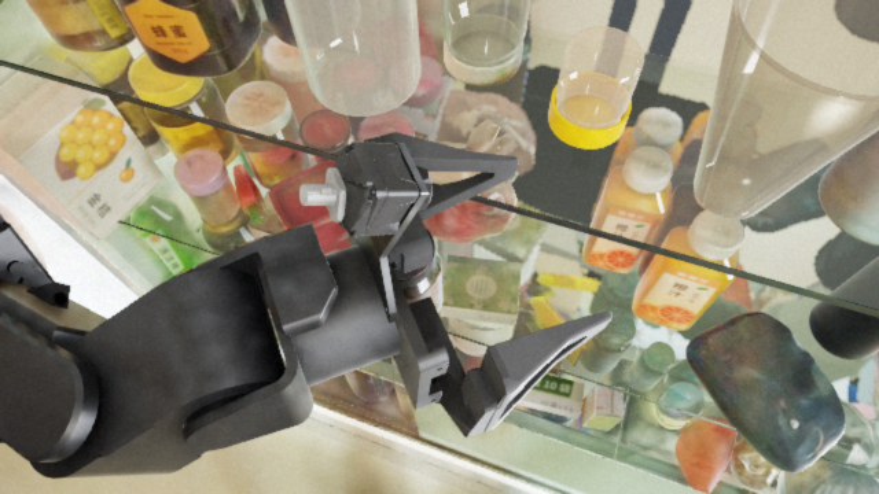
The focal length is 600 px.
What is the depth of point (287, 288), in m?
0.258
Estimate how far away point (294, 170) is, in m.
0.689
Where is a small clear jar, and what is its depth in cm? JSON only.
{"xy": [604, 67], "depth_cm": 36.4}
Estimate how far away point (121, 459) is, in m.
0.259
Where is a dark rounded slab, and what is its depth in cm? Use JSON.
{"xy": [751, 386], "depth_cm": 56.5}
